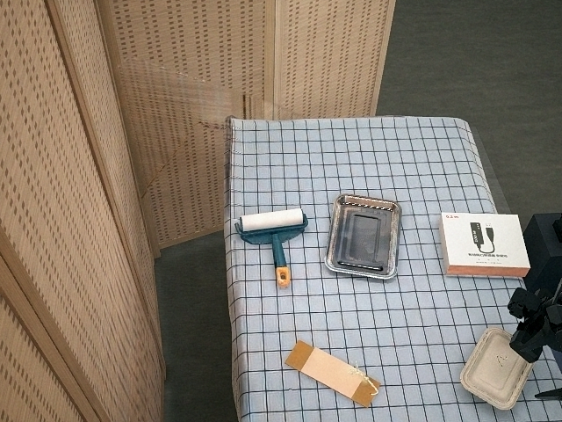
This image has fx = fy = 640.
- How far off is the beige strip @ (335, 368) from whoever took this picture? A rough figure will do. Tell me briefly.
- It's about 144 cm away.
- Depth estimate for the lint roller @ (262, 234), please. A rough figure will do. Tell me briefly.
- Looks like 166 cm.
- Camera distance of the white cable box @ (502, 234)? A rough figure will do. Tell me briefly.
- The white cable box @ (502, 234) sits about 164 cm away.
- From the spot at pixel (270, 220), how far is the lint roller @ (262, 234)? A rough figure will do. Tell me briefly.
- Estimated: 4 cm.
